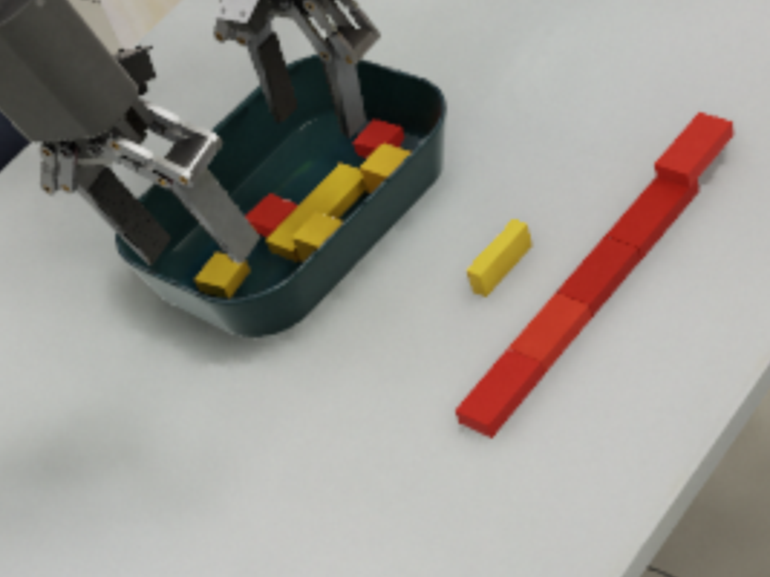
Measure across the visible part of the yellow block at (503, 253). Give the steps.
Actual size ~ 5.8 cm
Endpoints: (471, 288), (527, 227)
Apparent size = sqrt((527 - 471)**2 + (288 - 227)**2) = 83 px
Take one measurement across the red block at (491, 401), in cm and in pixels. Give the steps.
Actual size ~ 6.1 cm
Endpoints: (470, 428), (528, 357)
Apparent size = sqrt((528 - 470)**2 + (428 - 357)**2) = 92 px
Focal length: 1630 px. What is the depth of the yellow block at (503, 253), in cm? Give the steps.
Distance = focal length * actual size / apparent size = 1630 * 5.8 / 83 = 113.9 cm
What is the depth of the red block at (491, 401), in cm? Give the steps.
Distance = focal length * actual size / apparent size = 1630 * 6.1 / 92 = 108.1 cm
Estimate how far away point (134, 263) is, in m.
1.15
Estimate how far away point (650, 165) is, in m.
1.16
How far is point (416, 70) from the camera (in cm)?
130.5
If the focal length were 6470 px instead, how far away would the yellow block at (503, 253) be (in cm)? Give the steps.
Distance = focal length * actual size / apparent size = 6470 * 5.8 / 83 = 452.1 cm
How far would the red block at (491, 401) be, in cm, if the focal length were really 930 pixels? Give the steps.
Distance = focal length * actual size / apparent size = 930 * 6.1 / 92 = 61.7 cm
